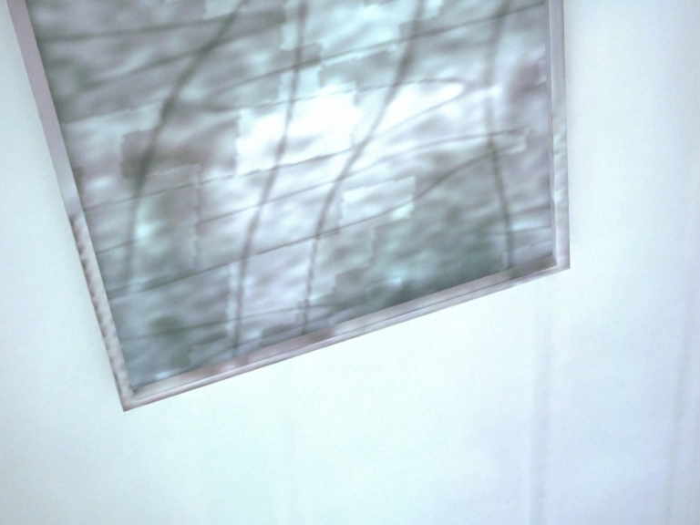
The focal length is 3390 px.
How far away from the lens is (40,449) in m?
2.09

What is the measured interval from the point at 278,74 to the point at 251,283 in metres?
0.21

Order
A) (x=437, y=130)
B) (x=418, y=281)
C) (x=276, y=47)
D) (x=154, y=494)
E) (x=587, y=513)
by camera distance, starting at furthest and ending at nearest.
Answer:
(x=587, y=513), (x=154, y=494), (x=418, y=281), (x=437, y=130), (x=276, y=47)

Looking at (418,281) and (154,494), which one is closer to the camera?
(418,281)

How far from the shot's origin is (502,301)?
2.12 m

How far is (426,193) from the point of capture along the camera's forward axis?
193.9 cm

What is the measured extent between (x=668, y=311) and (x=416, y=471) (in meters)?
0.21

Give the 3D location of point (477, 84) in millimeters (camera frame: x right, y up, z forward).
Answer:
(70, 98, 1856)

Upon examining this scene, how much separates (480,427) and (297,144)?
0.46m

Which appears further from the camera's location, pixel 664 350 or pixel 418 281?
pixel 664 350

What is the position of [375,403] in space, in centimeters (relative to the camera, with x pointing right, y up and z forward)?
(1.6, -9.0, 217.8)

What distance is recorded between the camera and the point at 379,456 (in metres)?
2.25

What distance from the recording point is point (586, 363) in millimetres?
2225

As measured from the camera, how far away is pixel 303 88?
71.01 inches

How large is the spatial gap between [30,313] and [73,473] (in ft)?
0.69

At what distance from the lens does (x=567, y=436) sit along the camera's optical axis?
231.0 centimetres

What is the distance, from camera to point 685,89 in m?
1.96

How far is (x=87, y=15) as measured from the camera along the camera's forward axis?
168.3 centimetres

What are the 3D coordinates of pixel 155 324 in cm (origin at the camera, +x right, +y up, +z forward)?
(-11.3, -3.6, 196.6)

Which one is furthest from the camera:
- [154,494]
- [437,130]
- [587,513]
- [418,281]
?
[587,513]

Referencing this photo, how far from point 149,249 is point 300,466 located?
1.202ft

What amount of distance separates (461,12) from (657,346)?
1.659ft

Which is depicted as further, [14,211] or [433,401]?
[433,401]
